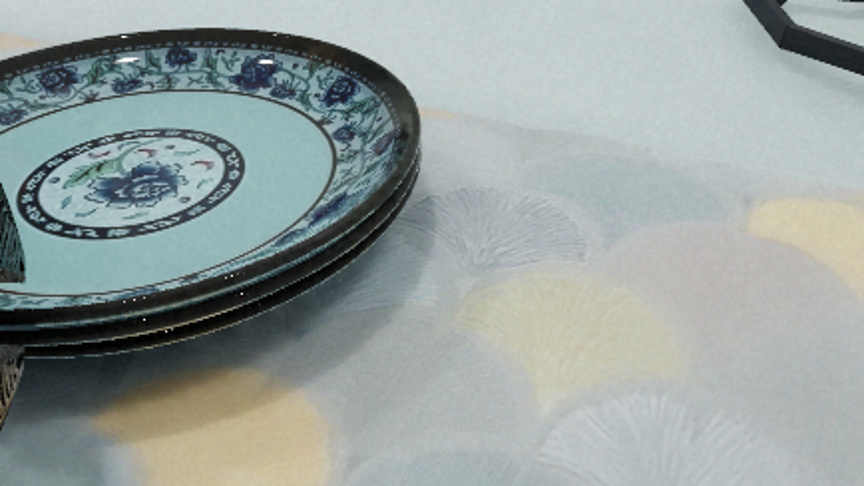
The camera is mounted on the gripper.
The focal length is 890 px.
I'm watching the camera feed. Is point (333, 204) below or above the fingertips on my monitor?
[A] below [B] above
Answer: B
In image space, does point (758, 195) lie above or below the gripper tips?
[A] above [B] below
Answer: A
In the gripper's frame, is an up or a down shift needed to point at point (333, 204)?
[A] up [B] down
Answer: A
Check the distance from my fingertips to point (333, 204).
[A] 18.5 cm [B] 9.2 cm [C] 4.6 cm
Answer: B
